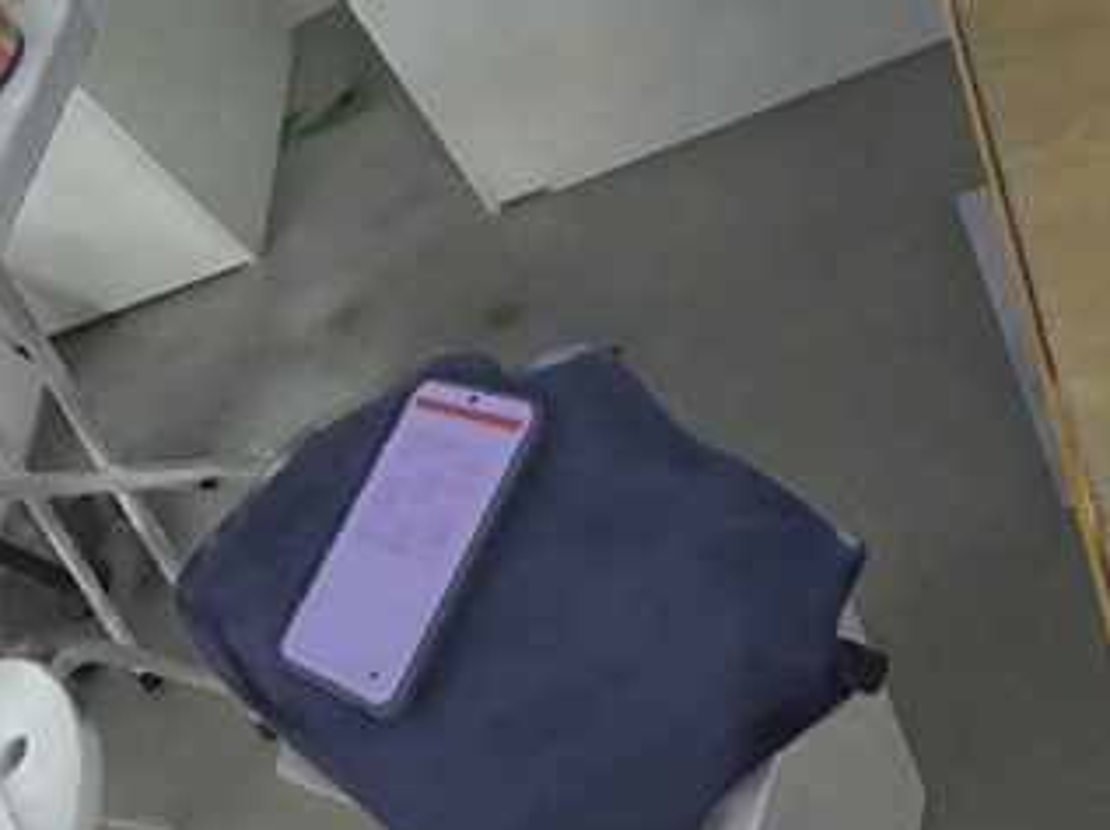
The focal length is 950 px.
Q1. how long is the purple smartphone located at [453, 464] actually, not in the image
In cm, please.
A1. ~15.9 centimeters

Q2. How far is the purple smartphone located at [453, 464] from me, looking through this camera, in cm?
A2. ~44.2 centimeters

